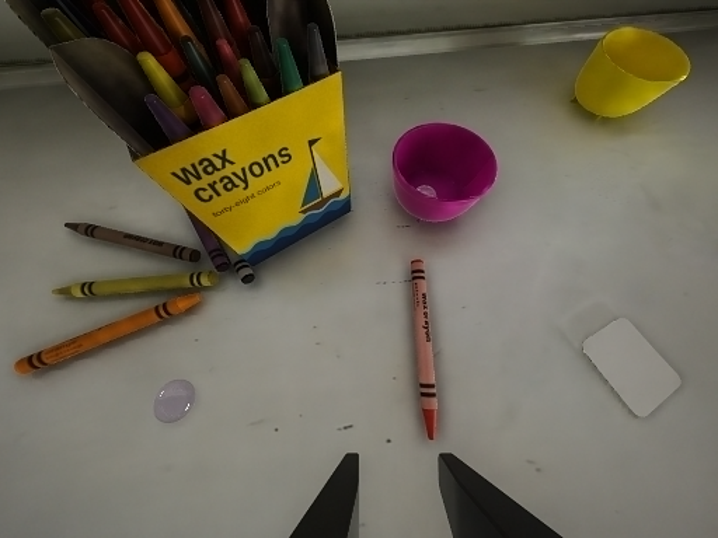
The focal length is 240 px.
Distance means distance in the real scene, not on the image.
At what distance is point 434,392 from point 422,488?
1.66 inches

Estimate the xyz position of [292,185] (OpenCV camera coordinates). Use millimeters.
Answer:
(-31, -39, 114)

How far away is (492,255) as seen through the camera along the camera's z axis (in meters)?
0.153

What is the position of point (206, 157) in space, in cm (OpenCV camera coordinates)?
(-5.1, -3.8, 8.1)

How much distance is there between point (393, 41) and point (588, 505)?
0.338 meters

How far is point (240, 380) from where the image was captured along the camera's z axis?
0.419 feet

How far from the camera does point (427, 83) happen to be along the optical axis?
0.690ft

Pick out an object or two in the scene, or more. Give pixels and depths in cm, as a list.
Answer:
- magenta container (446, 146): 15.7 cm
- translucent gem (173, 398): 11.6 cm
- white rectangular slab (640, 387): 12.5 cm
- green crayon (288, 74): 7.7 cm
- yellow container (634, 73): 19.2 cm
- orange crayon (152, 313): 13.2 cm

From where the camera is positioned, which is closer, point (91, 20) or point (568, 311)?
point (91, 20)

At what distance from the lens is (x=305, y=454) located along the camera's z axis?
11.6 cm

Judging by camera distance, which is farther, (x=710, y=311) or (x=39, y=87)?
(x=39, y=87)

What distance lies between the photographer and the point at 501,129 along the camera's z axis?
0.191 m

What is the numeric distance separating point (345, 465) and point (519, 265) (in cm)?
14.6

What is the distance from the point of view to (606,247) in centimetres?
15.5

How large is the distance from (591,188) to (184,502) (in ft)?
0.991

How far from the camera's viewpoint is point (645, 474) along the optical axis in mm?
114

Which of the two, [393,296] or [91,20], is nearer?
[91,20]

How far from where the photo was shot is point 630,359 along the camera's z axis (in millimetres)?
130
